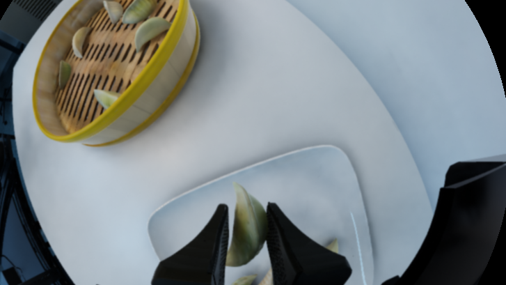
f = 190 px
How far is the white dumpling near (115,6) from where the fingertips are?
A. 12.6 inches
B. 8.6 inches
A
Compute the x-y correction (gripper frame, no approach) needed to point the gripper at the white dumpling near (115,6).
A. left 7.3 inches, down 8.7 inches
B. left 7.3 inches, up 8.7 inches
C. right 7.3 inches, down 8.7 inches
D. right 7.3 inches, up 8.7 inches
B
